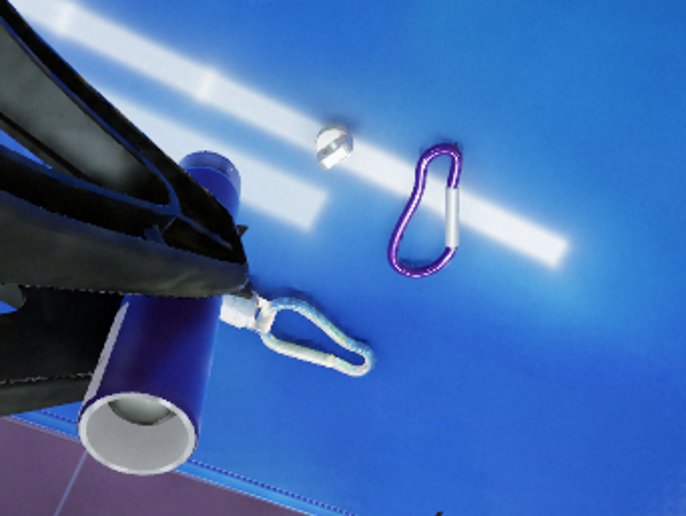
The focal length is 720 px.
**The purple carabiner clip located at (450, 237) and point (608, 468): how much farther off is the second one (mm)?**
66 mm.

**Point (546, 147) and point (370, 510): how much farther off is the second one (mm)?**
88 mm.

**Point (622, 225) and point (323, 468): how much farther off is the second one (mm)?**
57 mm.

**What's the range from the camera to the silver end cap located at (333, 145) (mm)?**
206 mm.

**Quick one: depth of point (215, 414) (mm)?**
270 mm.

**What depth would a depth sensor at the camera report for point (656, 249) (mm)?**
236 mm.

**How far is it from the purple carabiner clip located at (450, 237) over to point (370, 510) (mm)?**
138 mm.

